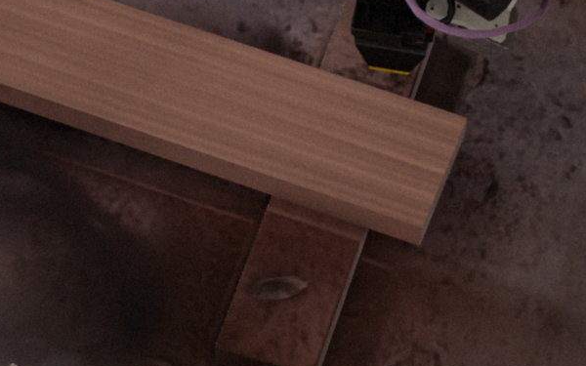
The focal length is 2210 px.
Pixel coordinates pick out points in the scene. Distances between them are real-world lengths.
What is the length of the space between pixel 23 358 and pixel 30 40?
0.28 meters

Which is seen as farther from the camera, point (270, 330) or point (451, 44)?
point (451, 44)

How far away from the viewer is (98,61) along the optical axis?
1.86 m

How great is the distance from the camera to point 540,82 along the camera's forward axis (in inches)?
75.83

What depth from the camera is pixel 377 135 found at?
1824 mm

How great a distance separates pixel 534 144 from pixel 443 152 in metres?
0.11

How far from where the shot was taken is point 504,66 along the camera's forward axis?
1.93 metres

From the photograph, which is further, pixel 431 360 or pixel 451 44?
pixel 451 44

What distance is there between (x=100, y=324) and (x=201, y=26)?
30.6 cm

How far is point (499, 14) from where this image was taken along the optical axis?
1.74 metres

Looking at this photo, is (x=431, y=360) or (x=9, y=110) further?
(x=9, y=110)

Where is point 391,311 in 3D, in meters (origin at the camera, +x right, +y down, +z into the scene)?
(0.080, 0.105, 1.808)

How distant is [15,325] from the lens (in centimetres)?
179.7

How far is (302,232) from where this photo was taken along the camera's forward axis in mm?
1812

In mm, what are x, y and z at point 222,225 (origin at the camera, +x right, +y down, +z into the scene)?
(-59, 36, 1848)

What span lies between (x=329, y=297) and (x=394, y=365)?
0.249 feet

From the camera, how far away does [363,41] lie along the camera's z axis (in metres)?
1.83
